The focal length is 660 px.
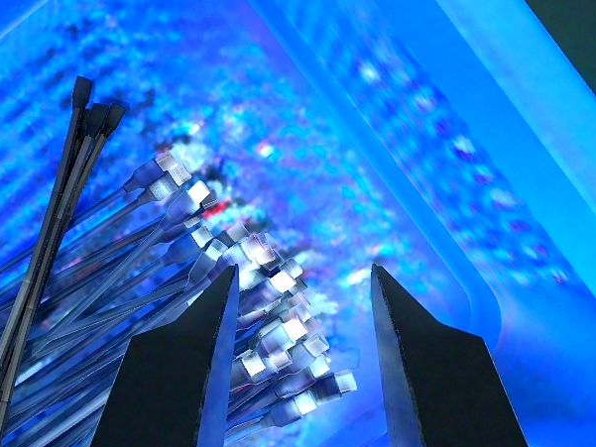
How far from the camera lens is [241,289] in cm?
29.1

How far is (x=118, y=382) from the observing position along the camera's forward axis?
87 millimetres

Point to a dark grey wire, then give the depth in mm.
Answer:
(18, 304), 291 mm

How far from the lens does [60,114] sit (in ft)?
1.04

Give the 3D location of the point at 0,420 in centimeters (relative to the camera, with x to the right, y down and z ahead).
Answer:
(-13.1, 8.7, 29.1)

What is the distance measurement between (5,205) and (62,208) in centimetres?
4.2

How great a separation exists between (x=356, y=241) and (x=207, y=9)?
5.15 inches

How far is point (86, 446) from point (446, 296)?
6.92 inches

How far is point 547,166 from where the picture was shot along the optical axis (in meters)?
0.18

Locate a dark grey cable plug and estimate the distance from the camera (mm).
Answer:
(82, 88), 310 mm

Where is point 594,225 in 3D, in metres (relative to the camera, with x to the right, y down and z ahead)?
(0.082, 0.001, 0.183)

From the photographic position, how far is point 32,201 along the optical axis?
32.0cm

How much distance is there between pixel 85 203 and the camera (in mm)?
319

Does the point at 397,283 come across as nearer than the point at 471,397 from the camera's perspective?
No

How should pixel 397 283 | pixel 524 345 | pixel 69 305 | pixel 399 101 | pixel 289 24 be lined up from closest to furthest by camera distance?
1. pixel 397 283
2. pixel 399 101
3. pixel 524 345
4. pixel 289 24
5. pixel 69 305

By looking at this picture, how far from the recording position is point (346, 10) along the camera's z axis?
0.24 m

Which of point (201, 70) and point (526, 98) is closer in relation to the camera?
point (526, 98)

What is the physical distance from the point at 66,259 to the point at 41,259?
0.02m

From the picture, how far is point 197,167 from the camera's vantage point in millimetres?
316
